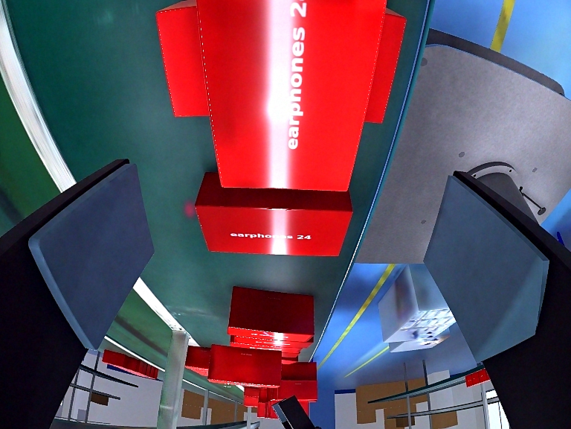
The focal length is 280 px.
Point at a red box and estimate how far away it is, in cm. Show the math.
Position in the image: (276, 309)
Edges: (229, 310), (314, 320)
Span in pixels = sqrt((314 - 229)^2 + (320 - 310)^2) = 86 px
Actual span: about 12.3 cm
Depth = focal length * actual span / span in pixels = 280 * 12.3 / 86 = 40.0 cm
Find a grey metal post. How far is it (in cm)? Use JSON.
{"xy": [180, 356], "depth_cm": 56.3}
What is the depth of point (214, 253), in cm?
33.5
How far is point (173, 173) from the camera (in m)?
0.237
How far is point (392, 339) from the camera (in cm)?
168.5
